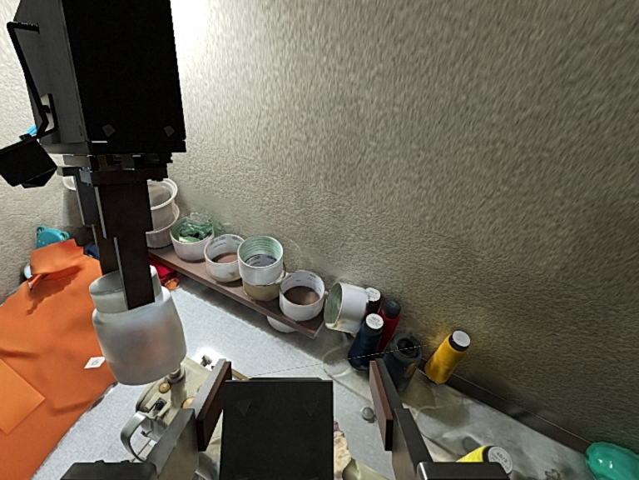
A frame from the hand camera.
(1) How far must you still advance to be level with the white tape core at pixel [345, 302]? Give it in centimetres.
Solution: approx. 37.9 centimetres
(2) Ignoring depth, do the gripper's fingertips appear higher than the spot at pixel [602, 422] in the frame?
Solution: yes
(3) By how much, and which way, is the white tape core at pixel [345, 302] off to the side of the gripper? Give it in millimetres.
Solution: right by 54 millimetres
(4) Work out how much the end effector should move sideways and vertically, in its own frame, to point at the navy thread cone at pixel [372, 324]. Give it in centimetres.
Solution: right by 9.7 centimetres, down by 13.7 centimetres
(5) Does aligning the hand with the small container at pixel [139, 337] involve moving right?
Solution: no
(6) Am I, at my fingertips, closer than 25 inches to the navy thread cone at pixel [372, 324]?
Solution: yes
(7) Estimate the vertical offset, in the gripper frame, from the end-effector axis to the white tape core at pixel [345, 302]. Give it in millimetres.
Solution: down by 105 millimetres
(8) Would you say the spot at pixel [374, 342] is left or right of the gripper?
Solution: right
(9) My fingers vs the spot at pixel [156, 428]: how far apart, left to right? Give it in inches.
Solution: left by 6.4 inches
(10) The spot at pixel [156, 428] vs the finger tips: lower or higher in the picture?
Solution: lower
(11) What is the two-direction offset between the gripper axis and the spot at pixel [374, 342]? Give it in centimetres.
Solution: right by 10.3 centimetres, down by 17.3 centimetres
